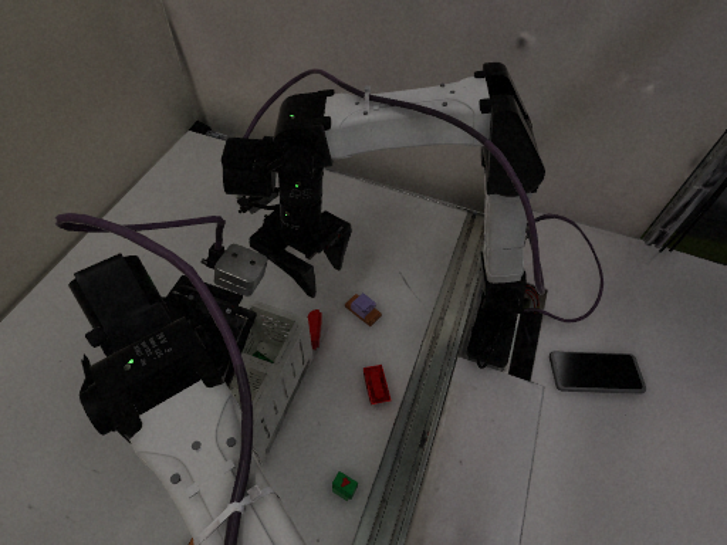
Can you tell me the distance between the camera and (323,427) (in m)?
0.758

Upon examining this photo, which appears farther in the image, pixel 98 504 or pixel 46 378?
pixel 46 378

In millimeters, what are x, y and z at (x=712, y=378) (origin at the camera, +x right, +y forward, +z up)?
(603, 834, -183)

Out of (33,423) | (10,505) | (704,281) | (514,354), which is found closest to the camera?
(10,505)

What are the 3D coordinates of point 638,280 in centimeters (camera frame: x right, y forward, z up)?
(54.4, 95.5, -1.5)

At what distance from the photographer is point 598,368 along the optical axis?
825 mm

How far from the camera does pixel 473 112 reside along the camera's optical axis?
50.6 cm

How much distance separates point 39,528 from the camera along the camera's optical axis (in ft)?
2.162

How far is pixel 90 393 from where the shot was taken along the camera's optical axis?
0.308 m

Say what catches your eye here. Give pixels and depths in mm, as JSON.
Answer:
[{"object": "red rectangular toy brick", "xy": [374, 389], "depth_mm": 776}, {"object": "black phone", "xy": [570, 368], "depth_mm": 823}, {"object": "small green toy brick", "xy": [344, 487], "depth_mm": 677}]

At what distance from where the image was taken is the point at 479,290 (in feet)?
3.035

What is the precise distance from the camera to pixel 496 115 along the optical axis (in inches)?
19.23

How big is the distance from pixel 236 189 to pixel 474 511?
55.6 cm

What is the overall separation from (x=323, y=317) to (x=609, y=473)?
0.521 meters

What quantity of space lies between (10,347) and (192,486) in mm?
748

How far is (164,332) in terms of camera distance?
32.6 cm

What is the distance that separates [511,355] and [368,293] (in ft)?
0.922

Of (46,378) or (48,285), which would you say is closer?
(46,378)
